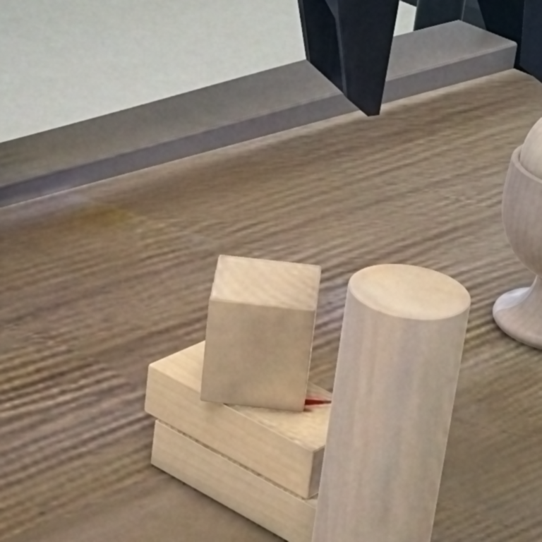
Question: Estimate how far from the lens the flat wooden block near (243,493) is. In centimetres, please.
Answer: Approximately 57.9 centimeters.

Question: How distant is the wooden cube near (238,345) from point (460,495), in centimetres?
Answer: Approximately 8.6 centimeters.

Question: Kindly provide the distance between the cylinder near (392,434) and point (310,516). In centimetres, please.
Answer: Approximately 6.1 centimeters.

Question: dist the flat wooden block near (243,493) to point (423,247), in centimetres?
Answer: Approximately 20.3 centimeters.

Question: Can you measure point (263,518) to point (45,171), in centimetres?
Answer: Approximately 22.5 centimeters.

